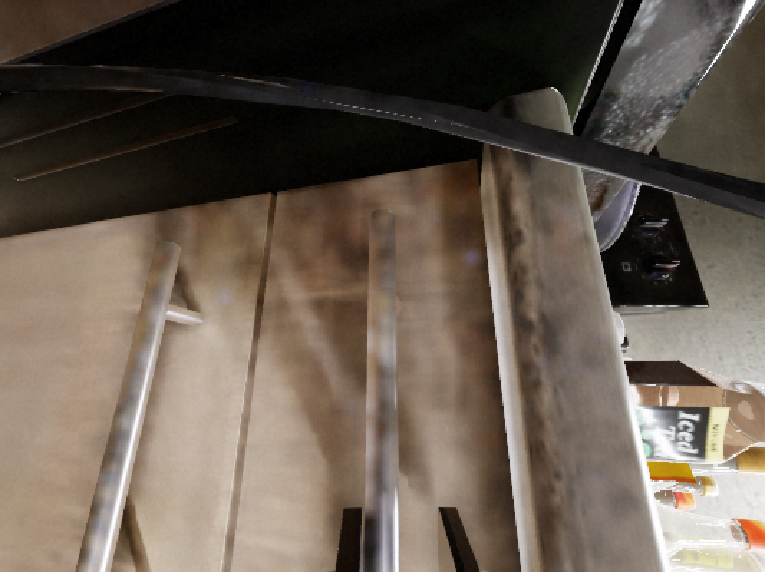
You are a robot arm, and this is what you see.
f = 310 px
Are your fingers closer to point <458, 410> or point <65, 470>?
point <458, 410>
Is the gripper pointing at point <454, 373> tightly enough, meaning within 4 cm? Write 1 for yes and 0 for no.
0
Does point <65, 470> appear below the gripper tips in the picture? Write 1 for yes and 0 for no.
0
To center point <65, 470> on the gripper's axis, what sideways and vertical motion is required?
left by 19.2 cm and down by 1.4 cm
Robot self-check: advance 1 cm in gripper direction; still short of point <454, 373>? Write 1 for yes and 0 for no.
1
